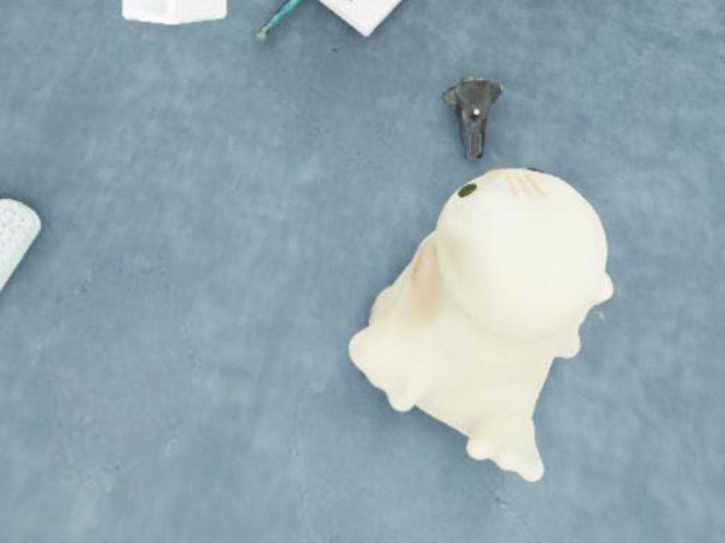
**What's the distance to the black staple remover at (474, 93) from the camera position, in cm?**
79.7 centimeters

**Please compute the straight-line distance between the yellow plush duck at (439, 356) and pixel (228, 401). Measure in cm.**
15.9 centimeters

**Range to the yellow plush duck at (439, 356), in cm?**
67.0 centimeters

